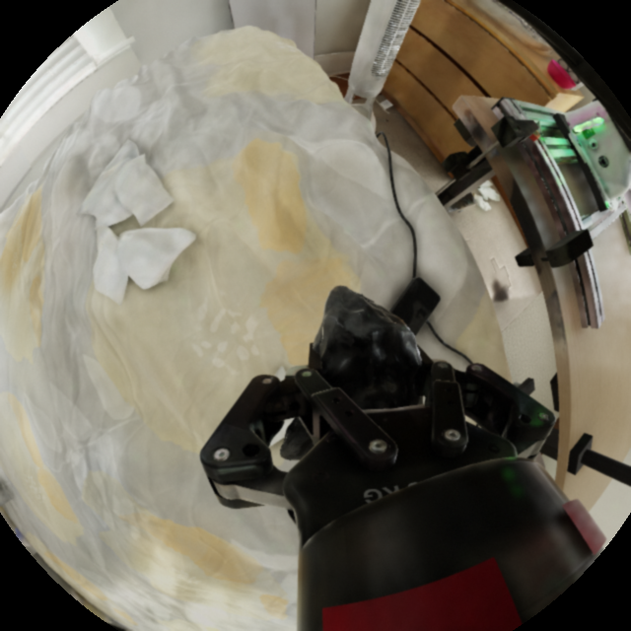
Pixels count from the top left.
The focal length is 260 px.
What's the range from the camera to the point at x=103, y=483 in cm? It's 26.4 cm away.
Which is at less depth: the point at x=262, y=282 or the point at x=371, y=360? The point at x=371, y=360 is nearer.
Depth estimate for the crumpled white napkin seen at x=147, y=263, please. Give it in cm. Roughly 27.7 cm from the viewpoint.
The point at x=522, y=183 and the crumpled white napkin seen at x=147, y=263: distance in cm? They're about 52.6 cm apart.
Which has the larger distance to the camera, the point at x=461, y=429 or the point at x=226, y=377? The point at x=226, y=377 lies farther out.
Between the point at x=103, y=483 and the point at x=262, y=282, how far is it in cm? About 44.9 cm, straight-line.
